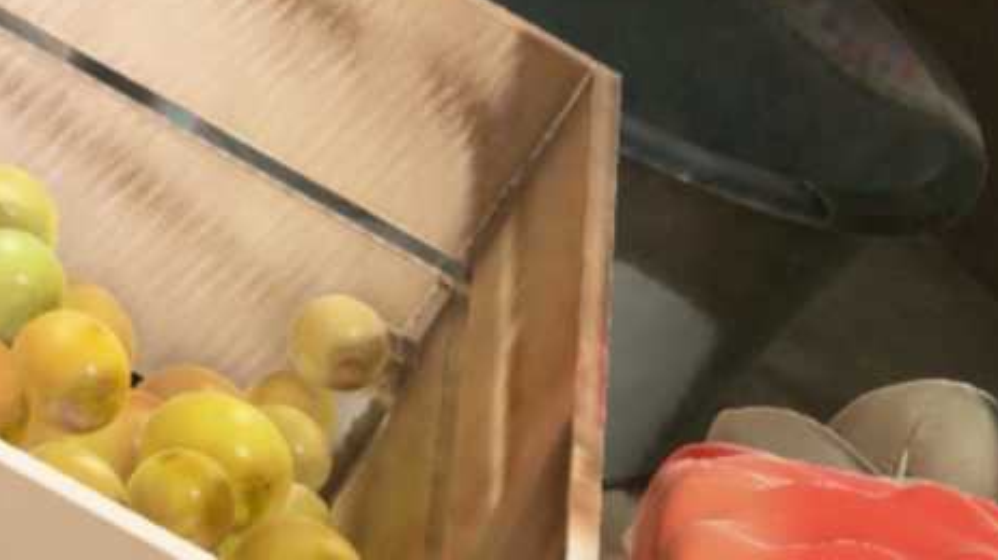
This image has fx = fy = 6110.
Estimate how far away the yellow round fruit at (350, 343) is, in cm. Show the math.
True size ≈ 3.4 cm
Opposite edges: (289, 343), (387, 343)
Size in the image = 387 - 289 = 98 px
Distance = focal length * true size / size in the image = 6110 * 3.4 / 98 = 212.0 cm
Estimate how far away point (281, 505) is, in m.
2.016
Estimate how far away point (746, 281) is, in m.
2.237
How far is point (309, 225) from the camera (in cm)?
213.0
